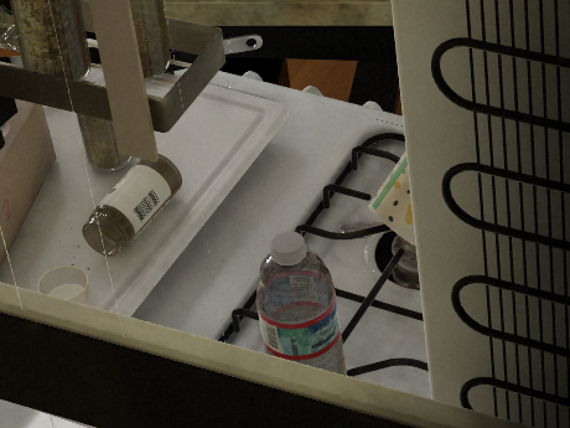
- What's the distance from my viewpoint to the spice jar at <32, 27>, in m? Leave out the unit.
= 1.30
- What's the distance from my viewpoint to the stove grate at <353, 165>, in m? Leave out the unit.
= 1.98
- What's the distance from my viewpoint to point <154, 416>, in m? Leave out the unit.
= 1.48
